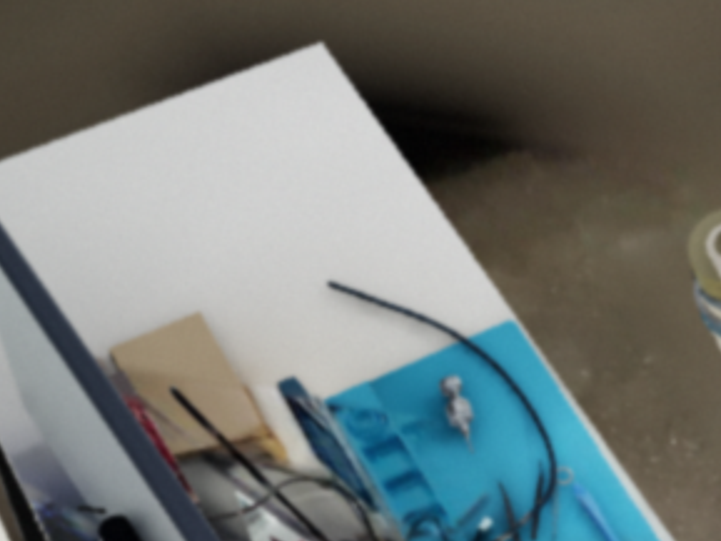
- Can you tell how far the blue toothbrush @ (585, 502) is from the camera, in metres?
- About 1.80 m from the camera.
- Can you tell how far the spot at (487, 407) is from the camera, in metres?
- About 1.89 m from the camera.
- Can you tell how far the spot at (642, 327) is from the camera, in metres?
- About 2.95 m from the camera.
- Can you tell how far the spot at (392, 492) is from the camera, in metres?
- About 1.83 m from the camera.
